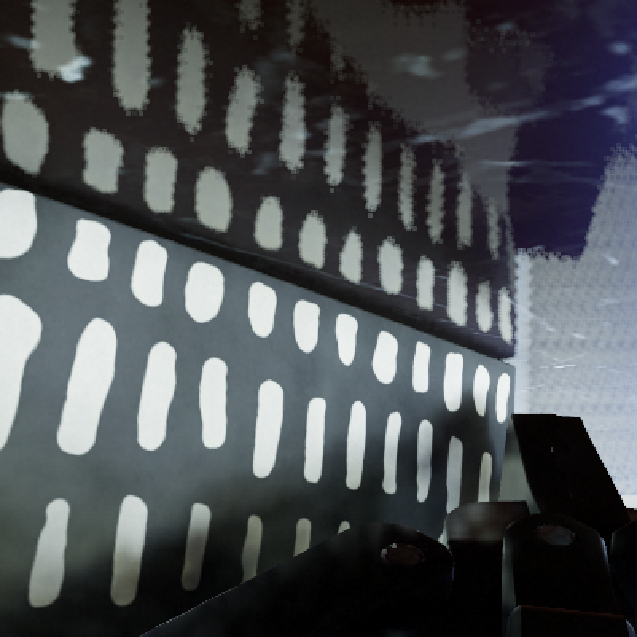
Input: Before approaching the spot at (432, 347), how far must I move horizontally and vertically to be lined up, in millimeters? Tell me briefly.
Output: Slide 17 mm left and 19 mm up.
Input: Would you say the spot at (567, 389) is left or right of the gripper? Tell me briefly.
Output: Right.
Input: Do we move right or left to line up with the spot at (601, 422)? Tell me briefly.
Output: Right, judging by the image.
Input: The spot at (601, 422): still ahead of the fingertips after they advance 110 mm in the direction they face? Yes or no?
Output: No.
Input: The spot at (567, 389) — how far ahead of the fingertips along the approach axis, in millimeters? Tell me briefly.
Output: 44 mm ahead.
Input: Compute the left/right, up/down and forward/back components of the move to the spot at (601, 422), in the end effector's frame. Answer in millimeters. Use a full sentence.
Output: Move the gripper 27 mm right, 24 mm down and 76 mm forward.
